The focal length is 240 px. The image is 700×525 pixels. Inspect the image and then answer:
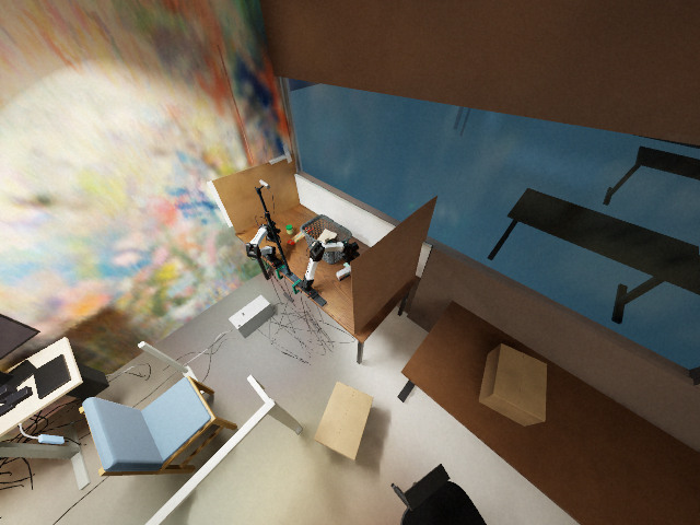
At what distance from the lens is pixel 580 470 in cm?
126.5

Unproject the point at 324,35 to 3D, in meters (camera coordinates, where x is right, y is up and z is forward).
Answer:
(-0.159, 1.402, 1.461)

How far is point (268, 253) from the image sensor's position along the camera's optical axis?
2060 mm

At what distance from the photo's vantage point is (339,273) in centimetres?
204.5

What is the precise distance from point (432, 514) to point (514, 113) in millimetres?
2148

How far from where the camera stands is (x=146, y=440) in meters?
1.462

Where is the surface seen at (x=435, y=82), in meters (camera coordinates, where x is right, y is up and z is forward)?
(0.443, 0.929, 1.221)

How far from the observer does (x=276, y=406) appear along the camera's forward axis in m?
1.356

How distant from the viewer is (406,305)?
262.3 cm

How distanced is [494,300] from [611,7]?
1469 millimetres

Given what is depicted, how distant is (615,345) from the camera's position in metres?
1.331

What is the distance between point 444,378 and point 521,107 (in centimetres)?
155.6

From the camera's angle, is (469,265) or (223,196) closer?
(469,265)

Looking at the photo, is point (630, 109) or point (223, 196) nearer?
point (630, 109)

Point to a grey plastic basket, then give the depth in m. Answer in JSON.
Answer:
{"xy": [316, 218], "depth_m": 2.237}

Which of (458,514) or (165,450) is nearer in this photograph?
(458,514)

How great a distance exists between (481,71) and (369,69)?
0.646 metres

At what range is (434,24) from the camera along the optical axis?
1.092 metres
